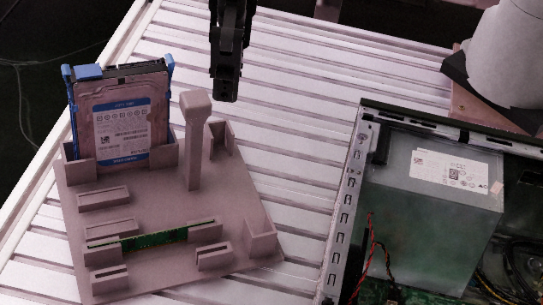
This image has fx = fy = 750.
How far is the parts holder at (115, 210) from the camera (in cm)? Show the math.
True size ≈ 22.1 cm
Edge pixels: (63, 217), (249, 172)
Size in pixels = √((249 − 63)² + (217 − 172)²) = 191 px
Distance = focal length × true size ÷ size in pixels = 750 × 22.1 ÷ 191 = 86.8 cm
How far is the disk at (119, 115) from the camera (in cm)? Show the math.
True size ≈ 10.7 cm
Edge pixels: (71, 120), (169, 110)
Size in pixels = √((169 − 71)² + (120 − 110)²) = 99 px
Distance = focal length × true size ÷ size in pixels = 750 × 10.7 ÷ 99 = 81.1 cm
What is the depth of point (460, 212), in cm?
72.9
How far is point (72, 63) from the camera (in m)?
2.145
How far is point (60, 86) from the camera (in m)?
2.073
